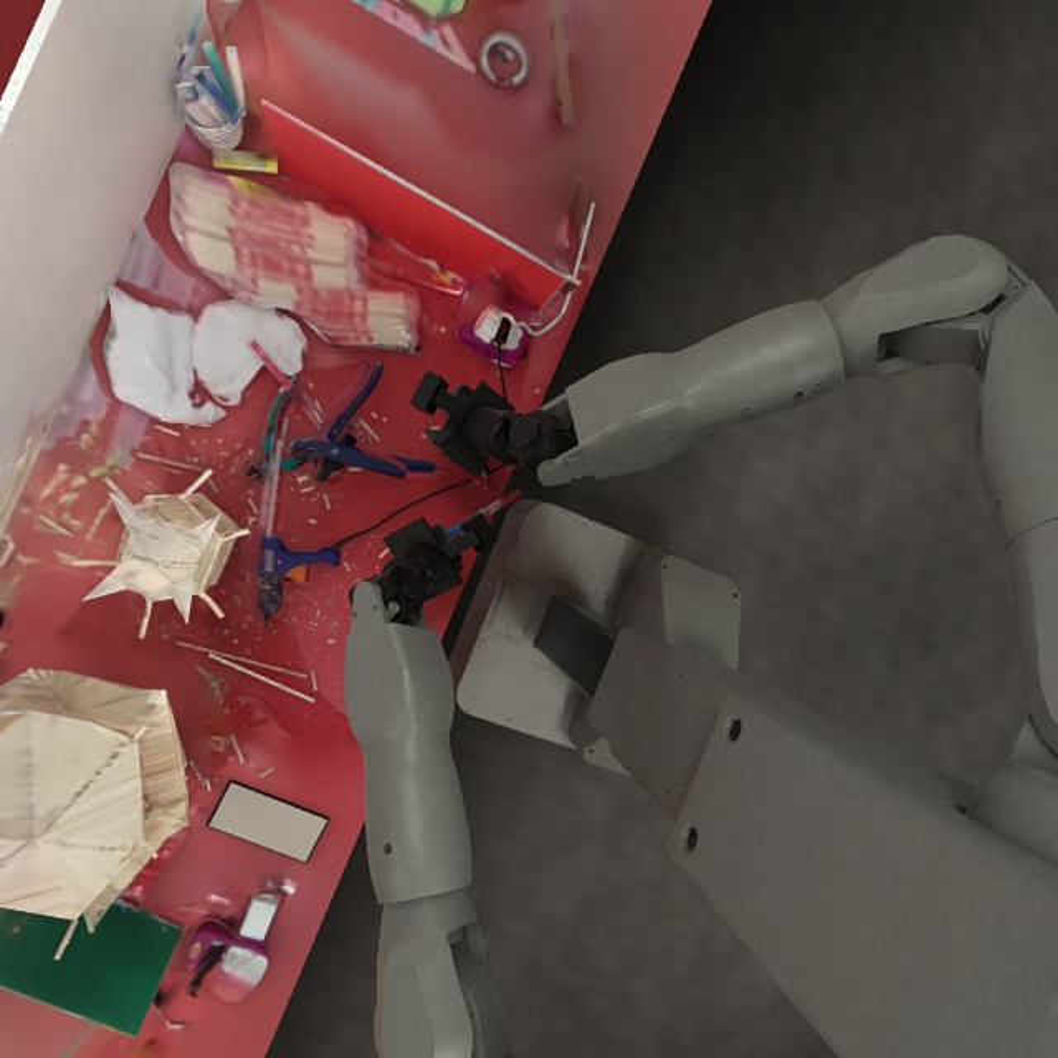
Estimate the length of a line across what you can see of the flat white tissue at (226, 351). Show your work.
Real span: about 14.6 cm
Edge pixels: (193, 370), (289, 319)
Span in the image = sqrt((289 - 193)^2 + (370 - 319)^2) = 109 px
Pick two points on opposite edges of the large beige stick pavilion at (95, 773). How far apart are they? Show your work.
Real span: about 29.6 cm
Edge pixels: (95, 677), (95, 927)
Span in the image = 927 - 677 = 250 px
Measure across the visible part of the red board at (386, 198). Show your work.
Real span: about 42.7 cm
Edge pixels: (269, 131), (560, 297)
Span in the image = sqrt((560 - 269)^2 + (297 - 131)^2) = 335 px
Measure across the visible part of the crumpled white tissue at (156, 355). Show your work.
Real span: about 11.0 cm
Edge pixels: (109, 372), (191, 344)
Span in the image = sqrt((191 - 109)^2 + (372 - 344)^2) = 87 px
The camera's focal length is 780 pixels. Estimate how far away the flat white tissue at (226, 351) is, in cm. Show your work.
Depth = focal length * real span / span in the image = 780 * 14.6 / 109 = 104.5 cm
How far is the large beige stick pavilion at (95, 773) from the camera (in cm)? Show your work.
Depth = focal length * real span / span in the image = 780 * 29.6 / 250 = 92.4 cm
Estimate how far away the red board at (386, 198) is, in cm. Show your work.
Depth = focal length * real span / span in the image = 780 * 42.7 / 335 = 99.4 cm
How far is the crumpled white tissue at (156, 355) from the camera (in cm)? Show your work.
Depth = focal length * real span / span in the image = 780 * 11.0 / 87 = 98.6 cm
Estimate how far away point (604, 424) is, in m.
0.807
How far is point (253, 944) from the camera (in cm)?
113.9
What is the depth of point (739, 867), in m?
0.704
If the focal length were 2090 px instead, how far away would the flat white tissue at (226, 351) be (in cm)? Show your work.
Depth = focal length * real span / span in the image = 2090 * 14.6 / 109 = 279.9 cm
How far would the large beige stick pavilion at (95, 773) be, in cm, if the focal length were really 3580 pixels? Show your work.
Depth = focal length * real span / span in the image = 3580 * 29.6 / 250 = 423.9 cm
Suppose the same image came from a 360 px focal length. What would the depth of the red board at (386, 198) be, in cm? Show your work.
Depth = focal length * real span / span in the image = 360 * 42.7 / 335 = 45.9 cm
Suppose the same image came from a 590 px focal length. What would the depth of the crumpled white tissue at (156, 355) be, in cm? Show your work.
Depth = focal length * real span / span in the image = 590 * 11.0 / 87 = 74.6 cm
